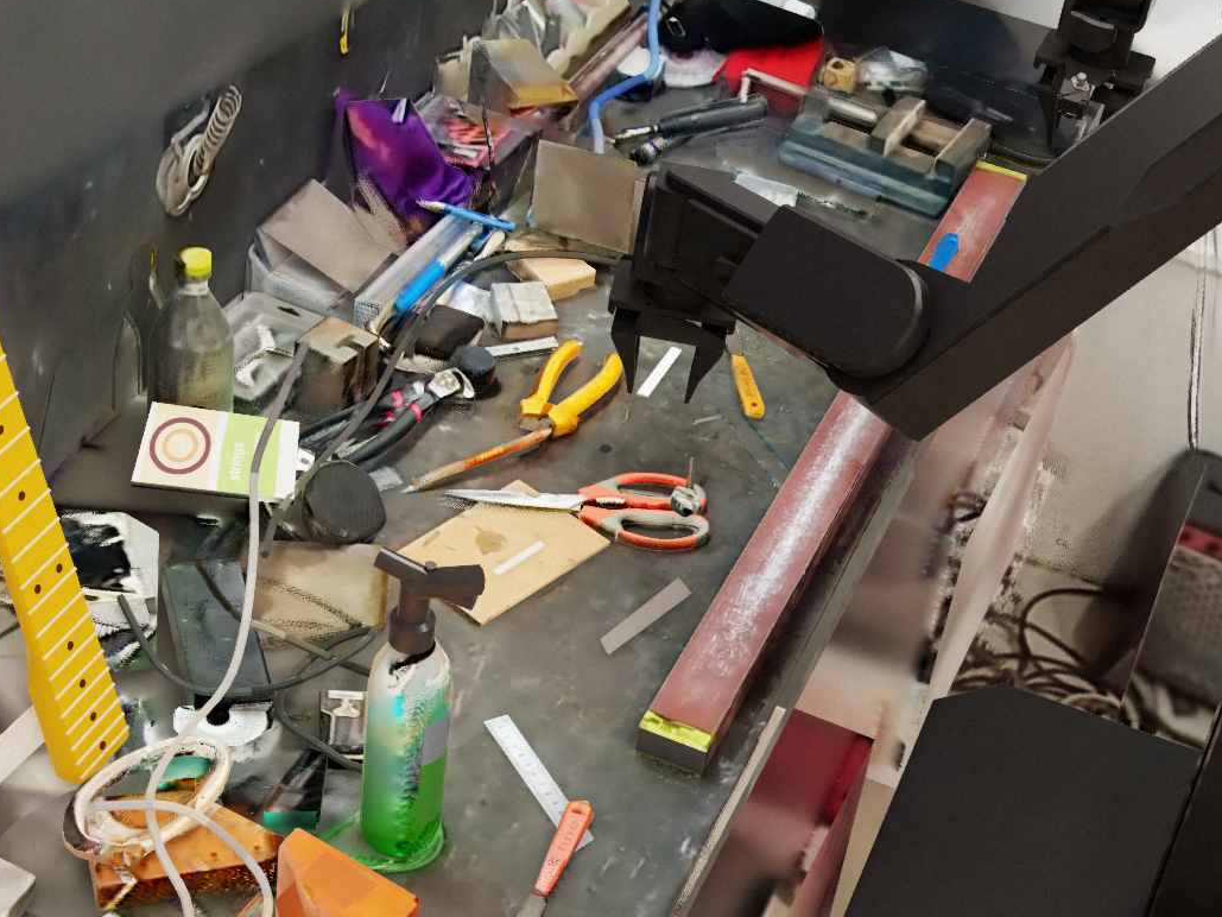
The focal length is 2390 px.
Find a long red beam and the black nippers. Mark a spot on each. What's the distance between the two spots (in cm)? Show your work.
Long red beam: at (690, 685), depth: about 172.8 cm
Black nippers: at (456, 387), depth: about 199.6 cm
Gap across the image: about 28.3 cm
Depth gap = 199.6 - 172.8 = 26.8 cm
Straight-line distance = sqrt(gap across the image^2 + depth gap^2) = sqrt(28.3^2 + 26.8^2) = 39.0 cm
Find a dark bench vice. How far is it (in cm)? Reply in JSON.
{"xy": [848, 134], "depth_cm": 240.7}
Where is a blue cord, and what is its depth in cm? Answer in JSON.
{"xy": [653, 33], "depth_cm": 248.6}
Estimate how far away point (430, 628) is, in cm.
149.7
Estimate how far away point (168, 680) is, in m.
1.643
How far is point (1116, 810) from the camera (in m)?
2.405
